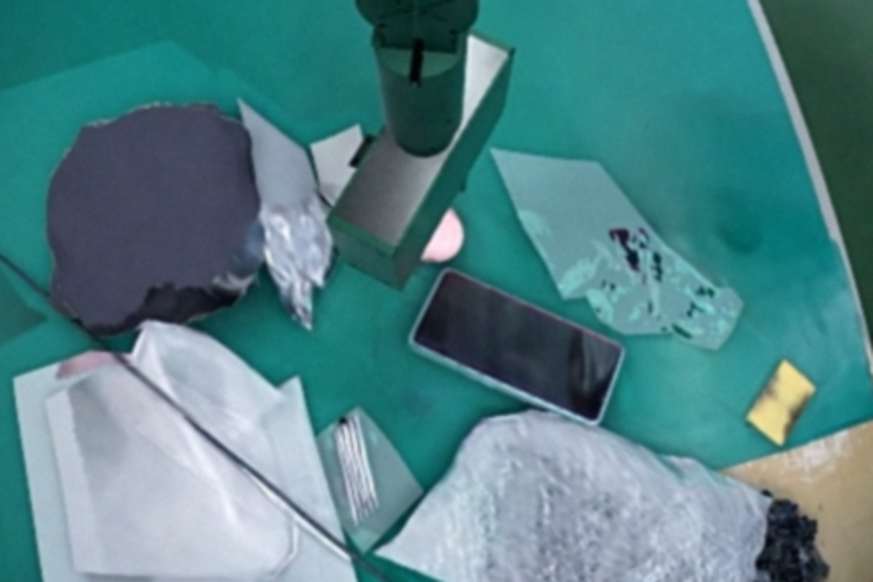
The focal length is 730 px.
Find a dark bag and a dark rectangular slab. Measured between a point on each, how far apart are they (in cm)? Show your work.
Dark bag: pixel (140, 193), depth: about 55.8 cm
Dark rectangular slab: pixel (482, 339), depth: about 56.8 cm
Offset in the image plane: about 30.3 cm
Depth offset = 56.8 - 55.8 = 1.0 cm
Distance = sqrt(offset in the image plane^2 + depth offset^2) = sqrt(30.3^2 + 1.0^2) = 30.3 cm
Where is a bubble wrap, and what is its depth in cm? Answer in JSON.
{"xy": [540, 497], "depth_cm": 51.5}
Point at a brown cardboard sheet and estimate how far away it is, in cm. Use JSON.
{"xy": [872, 545], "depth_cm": 54.0}
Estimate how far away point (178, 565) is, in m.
0.486
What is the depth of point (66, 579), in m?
0.481
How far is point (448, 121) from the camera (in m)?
0.373
